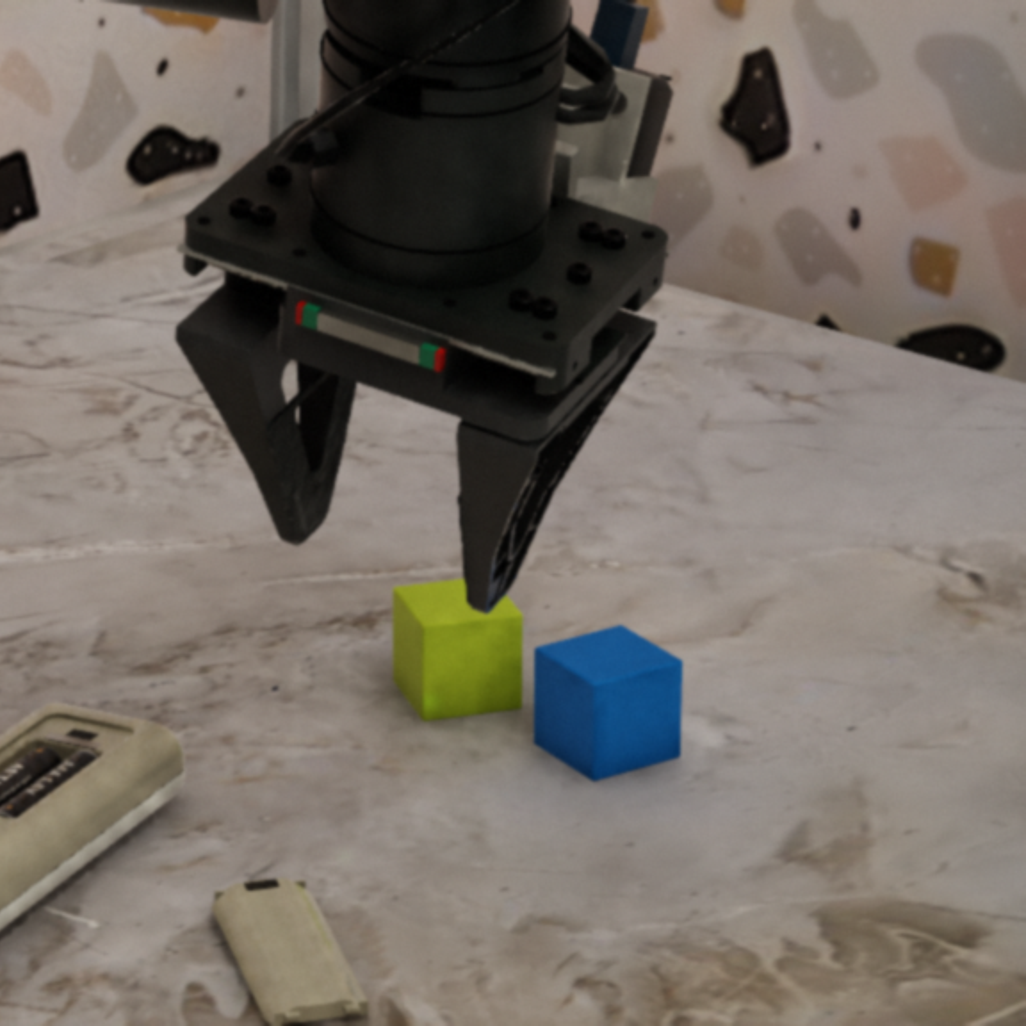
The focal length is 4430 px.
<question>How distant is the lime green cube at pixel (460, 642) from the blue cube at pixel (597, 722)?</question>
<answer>0.06 metres.</answer>
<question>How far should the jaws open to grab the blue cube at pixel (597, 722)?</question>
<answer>0.04 metres.</answer>
